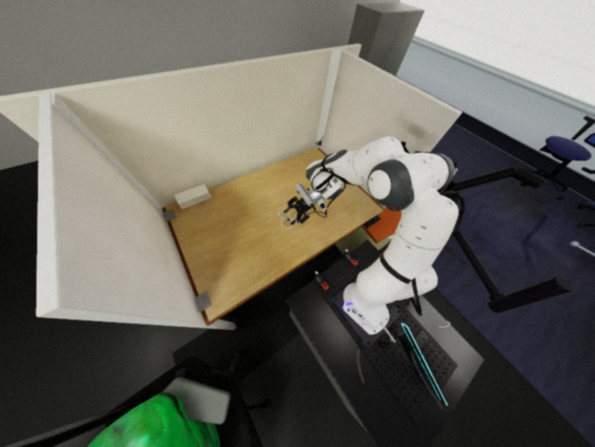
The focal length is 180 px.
- pixel (335, 204) distance from the white box at (201, 192) (cm): 83.7
- depth diff pixel (53, 344) - pixel (422, 253) (cm): 85.3
- pixel (426, 235) distance from lens (cm): 40.6
